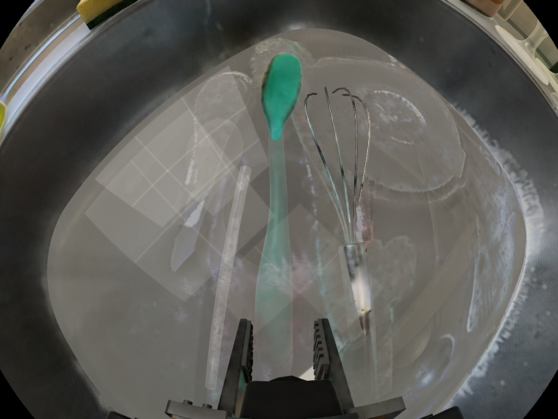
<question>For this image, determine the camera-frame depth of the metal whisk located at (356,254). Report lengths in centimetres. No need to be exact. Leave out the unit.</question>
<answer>11</answer>
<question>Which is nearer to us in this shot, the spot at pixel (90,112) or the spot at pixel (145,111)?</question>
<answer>spot at pixel (90,112)</answer>
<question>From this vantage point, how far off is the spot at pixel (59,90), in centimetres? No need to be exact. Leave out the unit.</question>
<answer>7</answer>
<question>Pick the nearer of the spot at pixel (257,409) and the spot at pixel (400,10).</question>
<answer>spot at pixel (257,409)</answer>
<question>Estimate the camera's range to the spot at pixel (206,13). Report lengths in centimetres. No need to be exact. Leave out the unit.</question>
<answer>11</answer>
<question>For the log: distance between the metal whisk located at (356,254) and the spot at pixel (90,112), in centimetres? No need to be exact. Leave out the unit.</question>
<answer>20</answer>
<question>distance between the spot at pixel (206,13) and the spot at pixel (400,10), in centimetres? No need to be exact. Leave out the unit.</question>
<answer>16</answer>
